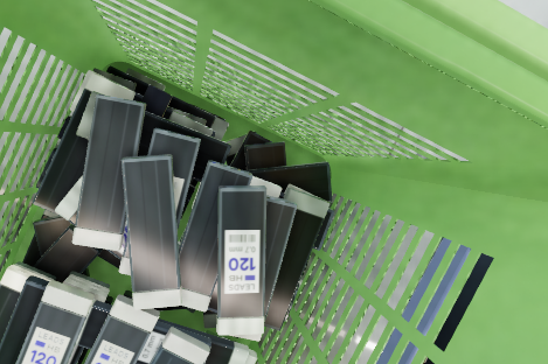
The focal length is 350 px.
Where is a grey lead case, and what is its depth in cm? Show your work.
Location: (98, 203)
Endpoints: (99, 230), (121, 98)
Span in the image = sqrt((121 - 99)^2 + (230 - 98)^2) = 134 px
Actual span ≈ 8.9 cm
Distance from the camera = focal length * actual span / span in the image = 350 * 8.9 / 134 = 23.2 cm
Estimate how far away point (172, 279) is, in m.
0.231
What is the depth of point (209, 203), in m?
0.236
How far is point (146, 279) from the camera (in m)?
0.230
